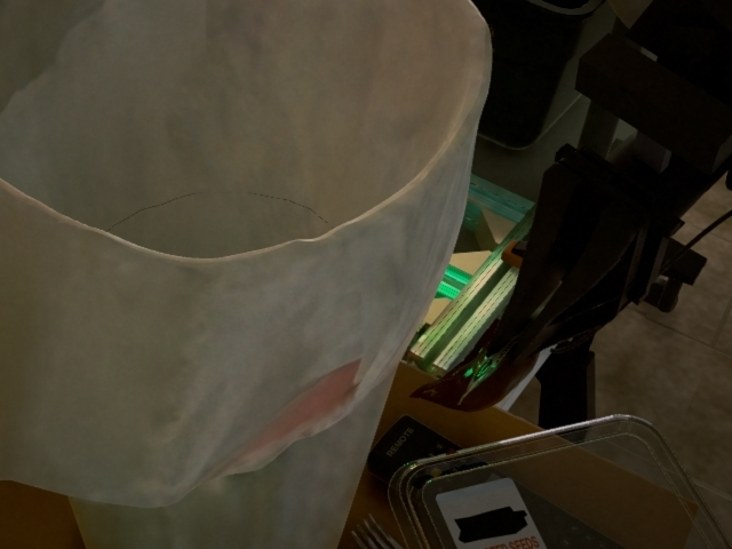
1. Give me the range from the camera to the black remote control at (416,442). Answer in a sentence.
The image puts the black remote control at (416,442) at a depth of 0.696 m.
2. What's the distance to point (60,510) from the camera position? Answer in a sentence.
The distance between the lens and point (60,510) is 0.661 m.
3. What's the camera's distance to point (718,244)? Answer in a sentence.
Relative to the camera, point (718,244) sits at a depth of 2.258 m.
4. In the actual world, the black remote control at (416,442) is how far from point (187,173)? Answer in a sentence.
The real-world distance between the black remote control at (416,442) and point (187,173) is approximately 0.231 m.
